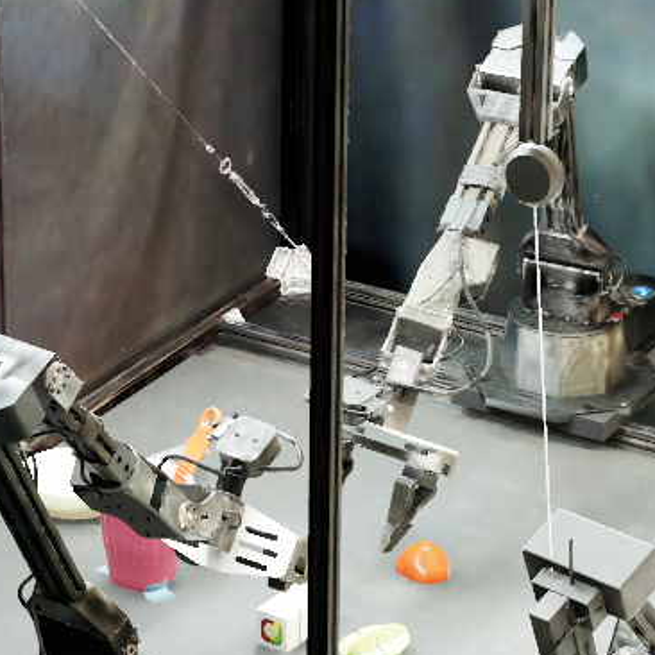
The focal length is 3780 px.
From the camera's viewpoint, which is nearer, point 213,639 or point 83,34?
point 213,639

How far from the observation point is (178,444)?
406.5 cm

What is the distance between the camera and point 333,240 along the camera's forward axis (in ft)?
9.506

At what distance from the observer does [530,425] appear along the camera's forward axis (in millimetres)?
4124

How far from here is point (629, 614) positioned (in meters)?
2.965

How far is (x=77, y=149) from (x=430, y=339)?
505 mm

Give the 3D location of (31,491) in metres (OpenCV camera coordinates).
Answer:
(-0.252, 0.139, 3.211)

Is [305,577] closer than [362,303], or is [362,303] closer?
[305,577]

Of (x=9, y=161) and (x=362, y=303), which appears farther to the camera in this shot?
(x=362, y=303)

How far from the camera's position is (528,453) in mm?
4056

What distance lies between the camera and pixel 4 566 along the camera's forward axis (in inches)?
149.79

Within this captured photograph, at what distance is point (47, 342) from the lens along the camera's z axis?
4046 mm

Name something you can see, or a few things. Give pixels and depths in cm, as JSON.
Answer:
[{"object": "green toy star fruit", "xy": [360, 652], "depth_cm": 359.5}]

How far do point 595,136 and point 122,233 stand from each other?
1.808ft

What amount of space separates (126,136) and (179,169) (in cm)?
13.2

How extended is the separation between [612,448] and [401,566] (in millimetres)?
380

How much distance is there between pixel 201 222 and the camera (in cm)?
428.0

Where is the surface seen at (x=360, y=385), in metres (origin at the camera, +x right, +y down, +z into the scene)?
(0.032, 0.056, 3.659)
